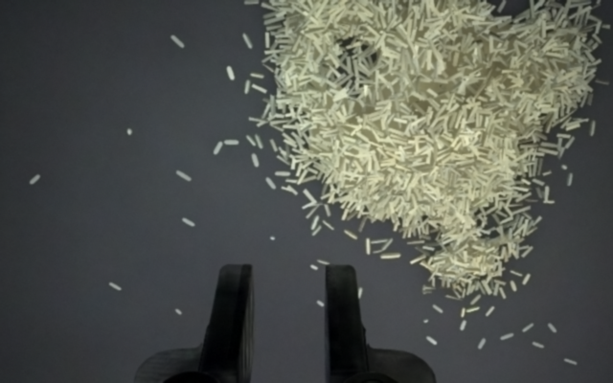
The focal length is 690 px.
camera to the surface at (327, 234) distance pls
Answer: Approximately 30.8 cm.
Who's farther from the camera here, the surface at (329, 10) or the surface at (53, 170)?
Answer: The surface at (53, 170) is the more distant one.
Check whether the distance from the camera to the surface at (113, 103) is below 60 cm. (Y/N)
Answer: Y
